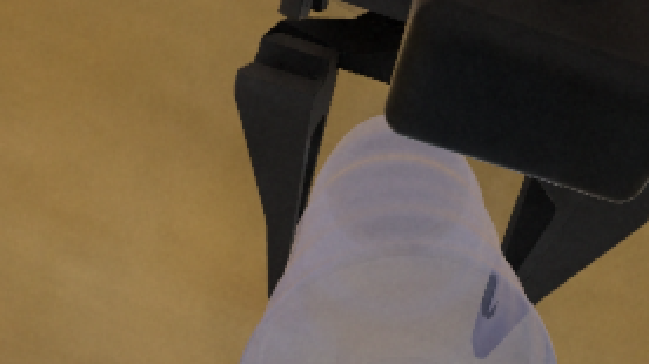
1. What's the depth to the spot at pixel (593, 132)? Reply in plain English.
9.1 cm or so.
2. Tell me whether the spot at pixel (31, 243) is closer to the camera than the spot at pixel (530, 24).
nope
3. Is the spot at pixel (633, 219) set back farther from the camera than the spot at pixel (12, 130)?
nope
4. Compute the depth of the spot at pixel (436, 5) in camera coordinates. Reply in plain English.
The camera is 8.7 cm from the spot at pixel (436, 5).
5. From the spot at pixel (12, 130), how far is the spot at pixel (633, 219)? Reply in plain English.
About 28.8 cm.
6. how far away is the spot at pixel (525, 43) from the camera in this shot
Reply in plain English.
Somewhere near 8.6 cm.
